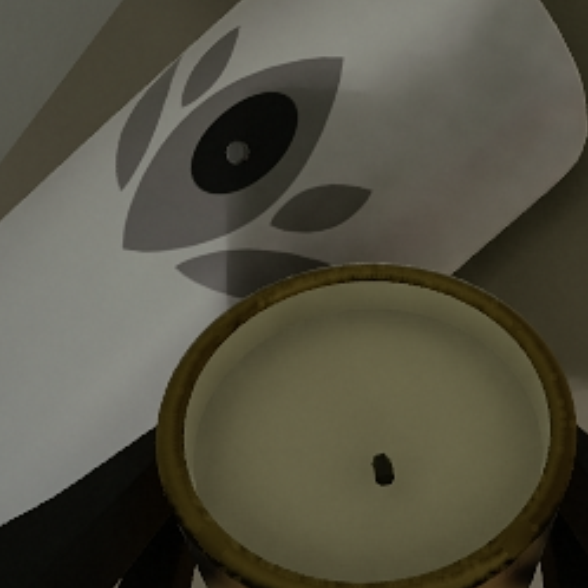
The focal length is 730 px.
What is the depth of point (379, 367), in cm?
10.7
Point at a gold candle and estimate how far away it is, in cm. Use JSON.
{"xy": [331, 480], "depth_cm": 9.3}
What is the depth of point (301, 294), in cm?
10.9
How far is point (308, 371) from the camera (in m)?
0.11
